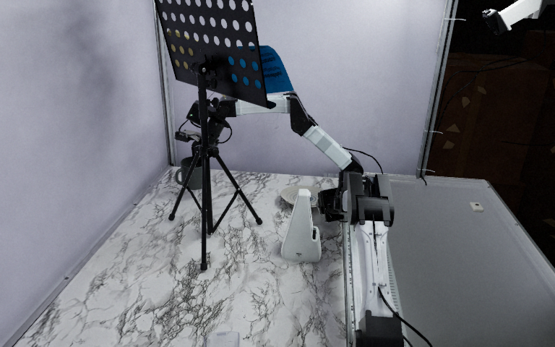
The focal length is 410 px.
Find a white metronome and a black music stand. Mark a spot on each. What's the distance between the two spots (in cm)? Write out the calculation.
White metronome: pixel (305, 248), depth ≈ 114.0 cm
Black music stand: pixel (212, 56), depth ≈ 104.2 cm
Difference across the image ≈ 55.9 cm
Depth difference = 114.0 - 104.2 = 9.8 cm
Total distance = √(difference across the image² + depth difference²) = √(55.9² + 9.8²) = 56.8 cm
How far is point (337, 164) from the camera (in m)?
1.429
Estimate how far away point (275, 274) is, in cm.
110.4
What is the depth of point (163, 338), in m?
0.899
